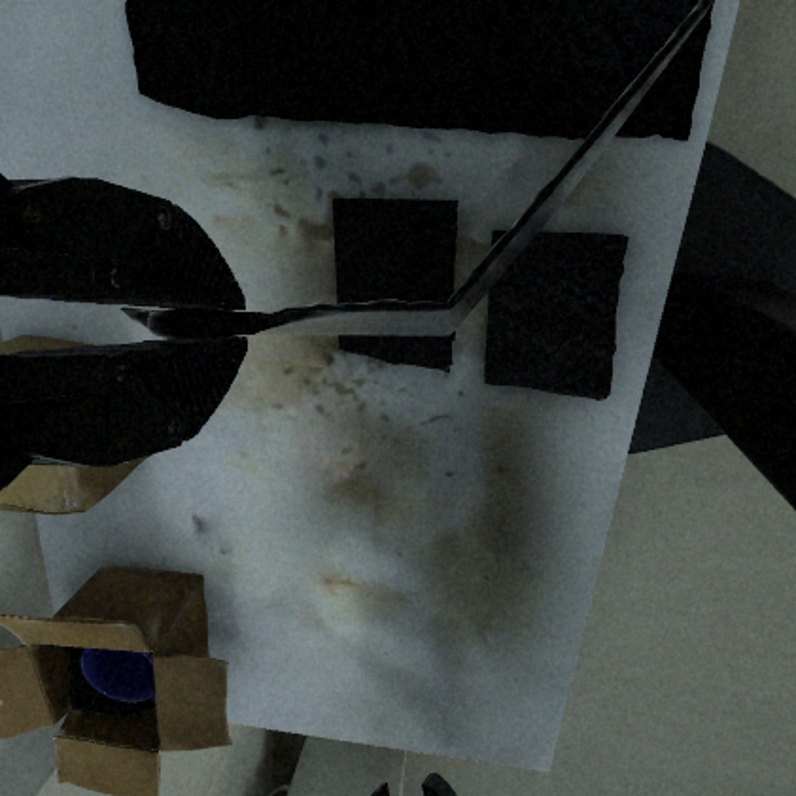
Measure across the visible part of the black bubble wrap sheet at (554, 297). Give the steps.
Actual size ~ 13.1 cm
Edge pixels: (544, 391), (562, 232)
Size in the image = sqrt((562 - 544)**2 + (391 - 232)**2) = 160 px
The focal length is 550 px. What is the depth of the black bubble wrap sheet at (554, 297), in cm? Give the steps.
Distance from the camera = focal length * actual size / size in the image = 550 * 13.1 / 160 = 45.0 cm
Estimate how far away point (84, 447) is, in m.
0.111
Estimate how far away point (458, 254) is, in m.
0.461
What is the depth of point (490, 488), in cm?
53.8
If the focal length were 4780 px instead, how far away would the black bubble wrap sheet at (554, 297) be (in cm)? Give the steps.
Distance from the camera = focal length * actual size / size in the image = 4780 * 13.1 / 160 = 391.4 cm
